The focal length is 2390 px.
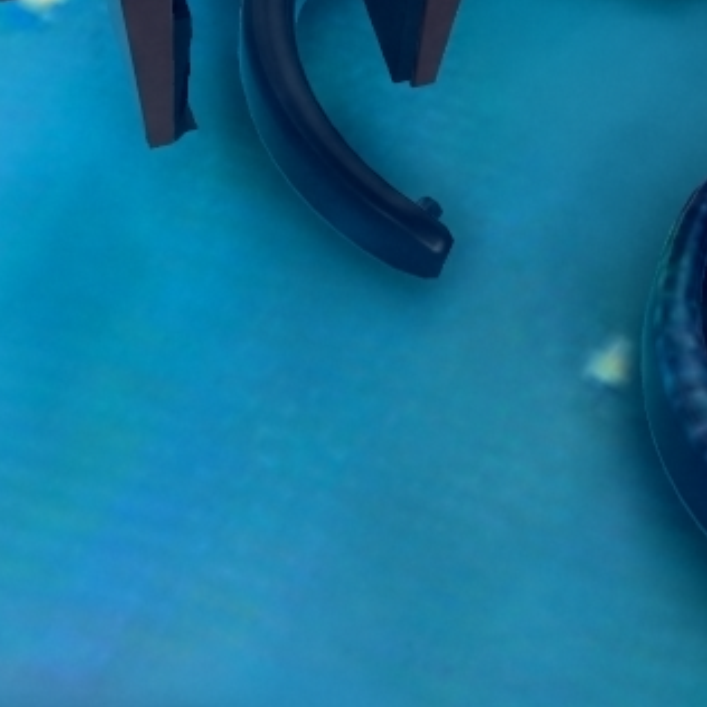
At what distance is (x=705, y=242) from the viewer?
15.32 inches

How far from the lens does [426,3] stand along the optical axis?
0.37 meters

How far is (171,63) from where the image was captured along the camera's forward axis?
367 millimetres

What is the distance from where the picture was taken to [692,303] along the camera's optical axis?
0.38 metres

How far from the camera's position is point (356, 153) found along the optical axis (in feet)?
1.30

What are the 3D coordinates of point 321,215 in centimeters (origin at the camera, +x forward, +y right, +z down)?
(40.4, -0.5, -2.3)

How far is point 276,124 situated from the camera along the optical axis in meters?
0.40

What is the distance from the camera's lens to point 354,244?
1.320ft

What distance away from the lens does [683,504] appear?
0.38 meters

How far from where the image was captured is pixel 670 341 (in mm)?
376
